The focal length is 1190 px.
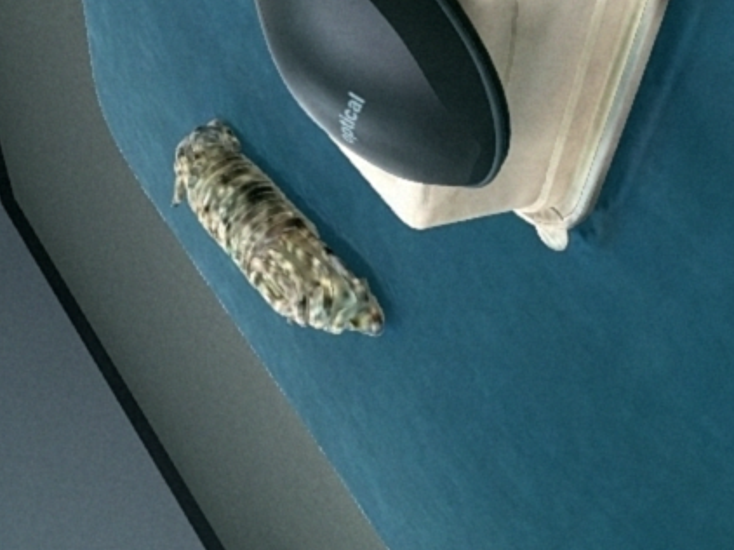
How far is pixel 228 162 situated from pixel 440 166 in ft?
1.20

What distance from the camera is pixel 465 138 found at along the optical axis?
0.973 ft

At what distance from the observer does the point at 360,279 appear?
60.3cm

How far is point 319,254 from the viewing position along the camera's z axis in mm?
607

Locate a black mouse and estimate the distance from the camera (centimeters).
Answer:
[376,56], 29.1 centimeters

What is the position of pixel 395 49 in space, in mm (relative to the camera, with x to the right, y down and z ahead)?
(7, -55, 288)

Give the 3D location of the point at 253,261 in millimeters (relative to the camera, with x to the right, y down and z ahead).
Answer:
(-58, -7, 605)

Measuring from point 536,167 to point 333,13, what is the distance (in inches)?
4.10

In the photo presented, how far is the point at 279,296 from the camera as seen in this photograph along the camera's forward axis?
2.040 ft

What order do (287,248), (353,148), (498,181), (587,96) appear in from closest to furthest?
(353,148), (587,96), (498,181), (287,248)

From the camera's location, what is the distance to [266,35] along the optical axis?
320 mm

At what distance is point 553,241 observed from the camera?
0.41 metres

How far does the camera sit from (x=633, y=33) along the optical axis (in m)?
0.32

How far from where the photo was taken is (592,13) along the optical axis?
0.32m

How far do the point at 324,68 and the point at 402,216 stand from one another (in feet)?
0.30

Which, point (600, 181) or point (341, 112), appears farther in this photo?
point (600, 181)

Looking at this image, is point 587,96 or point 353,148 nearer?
point 353,148

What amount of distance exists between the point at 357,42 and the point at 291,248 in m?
0.32
